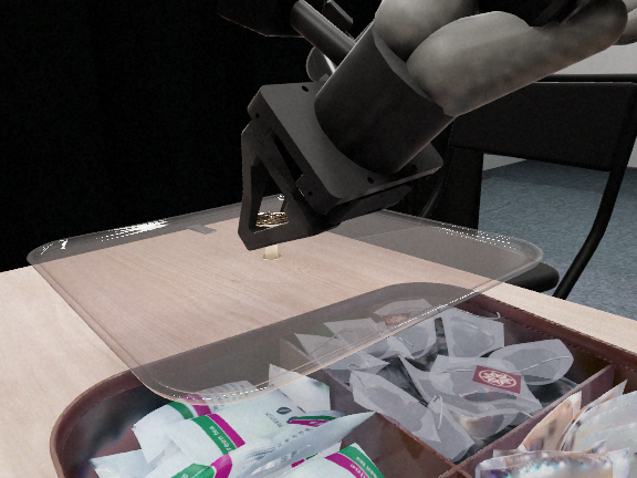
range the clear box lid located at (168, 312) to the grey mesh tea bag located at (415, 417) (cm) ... 12.6
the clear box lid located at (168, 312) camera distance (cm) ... 25.8
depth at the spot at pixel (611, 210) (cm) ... 99.5
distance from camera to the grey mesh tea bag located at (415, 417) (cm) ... 23.7
